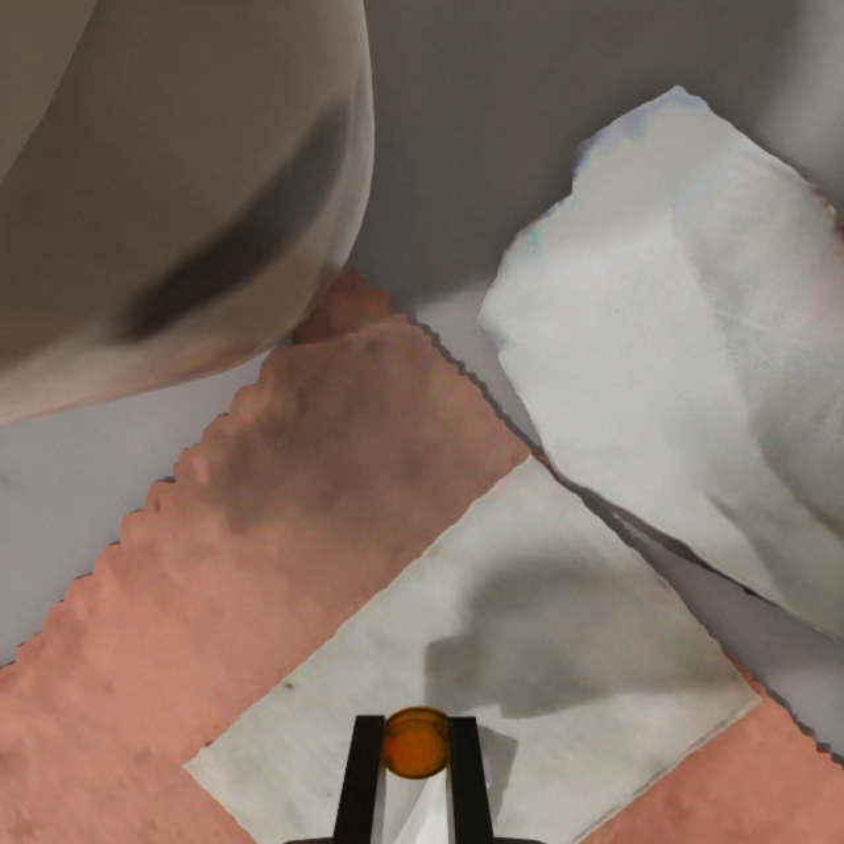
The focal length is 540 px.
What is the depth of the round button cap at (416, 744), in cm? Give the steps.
Actual size ≈ 1.6 cm
Edges: (416, 705), (416, 779)
Size in pixels = 779 - 705 = 74 px
Distance = focal length × actual size / size in pixels = 540 × 1.6 / 74 = 11.7 cm
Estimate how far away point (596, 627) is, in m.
0.139
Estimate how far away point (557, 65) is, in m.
0.120
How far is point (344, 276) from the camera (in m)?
0.126
